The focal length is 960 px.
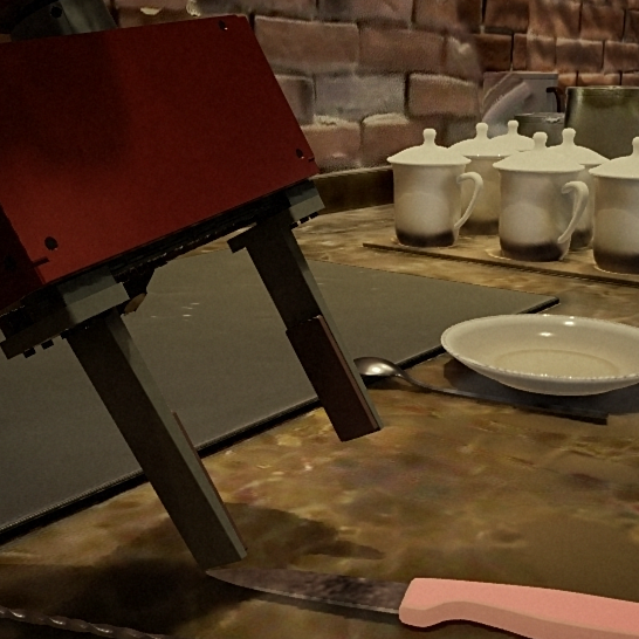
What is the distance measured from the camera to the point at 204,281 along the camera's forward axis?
93.0 cm

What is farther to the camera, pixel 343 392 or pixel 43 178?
pixel 343 392

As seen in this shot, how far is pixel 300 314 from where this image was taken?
1.333ft

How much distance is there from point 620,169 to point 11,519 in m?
0.714

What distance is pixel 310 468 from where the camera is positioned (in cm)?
50.7

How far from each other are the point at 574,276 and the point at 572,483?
1.739 ft

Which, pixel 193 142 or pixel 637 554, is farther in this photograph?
pixel 637 554

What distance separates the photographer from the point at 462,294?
87.8cm

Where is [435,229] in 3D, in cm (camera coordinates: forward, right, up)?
(110.4, 13.4, 10.3)

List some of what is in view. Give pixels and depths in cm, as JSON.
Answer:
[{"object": "white saucer", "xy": [547, 344], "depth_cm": 71.0}, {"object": "knife", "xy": [507, 603], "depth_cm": 35.7}]

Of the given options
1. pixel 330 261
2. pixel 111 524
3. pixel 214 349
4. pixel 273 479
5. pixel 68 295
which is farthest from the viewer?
pixel 330 261

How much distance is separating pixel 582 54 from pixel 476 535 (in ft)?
5.887

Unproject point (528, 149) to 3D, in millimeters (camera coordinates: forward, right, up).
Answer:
(1313, 286, 233)

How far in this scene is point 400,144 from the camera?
1.569 m

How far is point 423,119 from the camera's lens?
1.601 metres

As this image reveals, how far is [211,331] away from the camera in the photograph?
0.750 meters

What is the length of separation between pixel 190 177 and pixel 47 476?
206mm

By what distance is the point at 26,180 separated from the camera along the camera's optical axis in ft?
0.958
